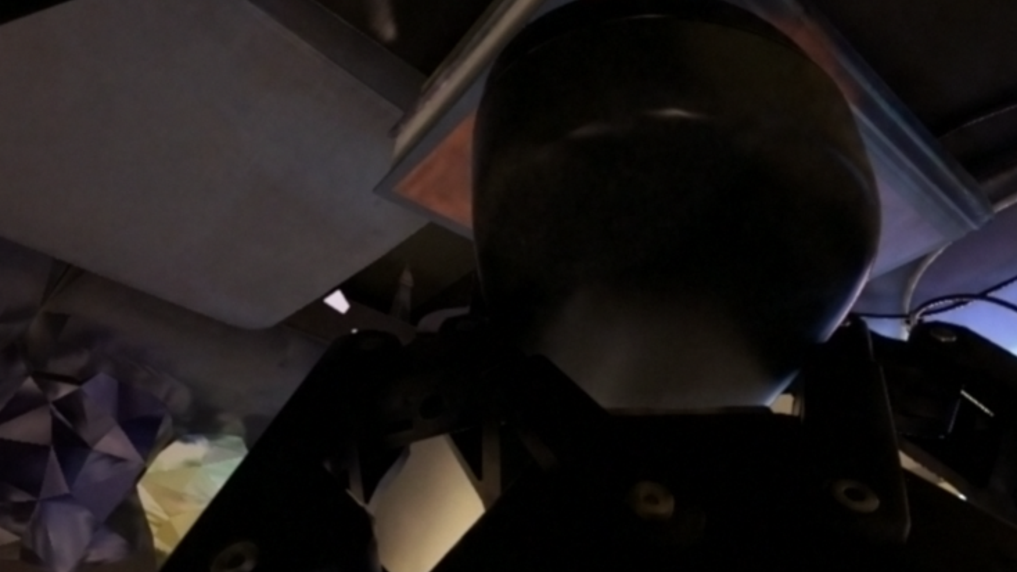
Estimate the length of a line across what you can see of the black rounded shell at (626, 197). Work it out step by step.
Actual span ≈ 6.1 cm
Endpoints: (471, 197), (879, 197)
Apparent span = 879 − 471 = 408 px
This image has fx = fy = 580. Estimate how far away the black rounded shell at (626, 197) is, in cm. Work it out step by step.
Distance from the camera = focal length × actual span ÷ apparent span = 580 × 6.1 ÷ 408 = 8.7 cm
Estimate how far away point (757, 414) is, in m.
0.096
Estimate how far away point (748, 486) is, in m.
0.081
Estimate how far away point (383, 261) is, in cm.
158.1
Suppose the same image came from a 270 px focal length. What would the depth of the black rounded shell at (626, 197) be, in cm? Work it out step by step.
Distance from the camera = focal length × actual span ÷ apparent span = 270 × 6.1 ÷ 408 = 4.0 cm
